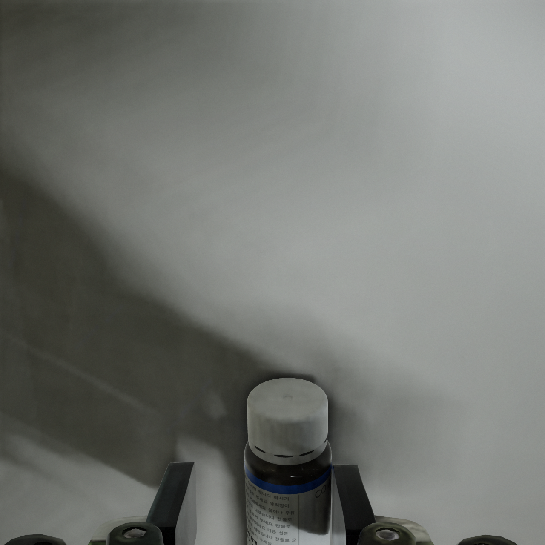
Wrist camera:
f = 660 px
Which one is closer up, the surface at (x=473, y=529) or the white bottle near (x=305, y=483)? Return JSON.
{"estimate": "white bottle near (x=305, y=483)"}
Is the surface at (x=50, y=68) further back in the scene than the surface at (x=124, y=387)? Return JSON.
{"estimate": false}
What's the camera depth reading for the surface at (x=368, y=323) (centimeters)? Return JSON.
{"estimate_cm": 17.9}
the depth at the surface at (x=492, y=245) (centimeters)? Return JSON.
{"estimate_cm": 17.0}
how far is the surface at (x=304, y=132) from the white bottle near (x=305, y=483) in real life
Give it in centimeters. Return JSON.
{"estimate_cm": 8.9}
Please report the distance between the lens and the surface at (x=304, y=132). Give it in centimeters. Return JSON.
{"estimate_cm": 16.0}
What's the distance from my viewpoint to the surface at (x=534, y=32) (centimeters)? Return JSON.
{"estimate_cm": 15.1}
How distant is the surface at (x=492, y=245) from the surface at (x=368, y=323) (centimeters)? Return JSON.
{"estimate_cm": 3.8}
